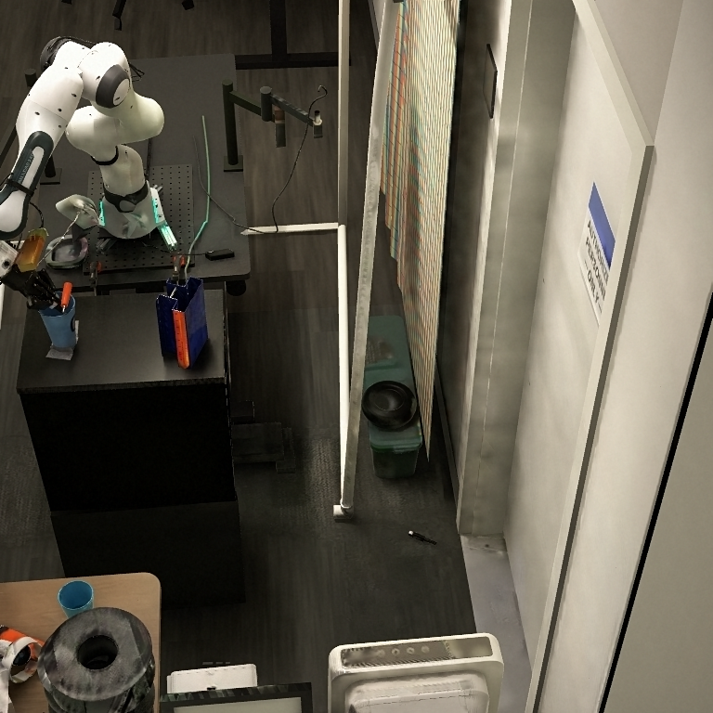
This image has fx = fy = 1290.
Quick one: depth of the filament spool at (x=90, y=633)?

7.9 ft.

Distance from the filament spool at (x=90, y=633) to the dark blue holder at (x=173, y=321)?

3.0 ft.

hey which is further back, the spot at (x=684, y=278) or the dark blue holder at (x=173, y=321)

The dark blue holder at (x=173, y=321).

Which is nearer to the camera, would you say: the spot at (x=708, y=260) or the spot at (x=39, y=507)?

The spot at (x=708, y=260).

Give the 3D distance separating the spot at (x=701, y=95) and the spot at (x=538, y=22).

3.9 ft.

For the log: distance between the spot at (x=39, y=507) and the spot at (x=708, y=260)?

9.5 ft.

